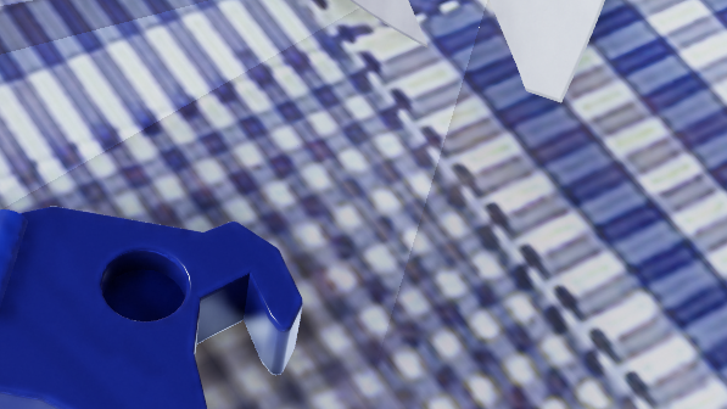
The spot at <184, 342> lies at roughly 16.3 cm from the camera.
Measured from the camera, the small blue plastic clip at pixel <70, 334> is 16.2 cm away.
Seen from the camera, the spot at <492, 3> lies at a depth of 21.0 cm.
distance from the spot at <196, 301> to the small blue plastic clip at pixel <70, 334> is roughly 1.3 cm
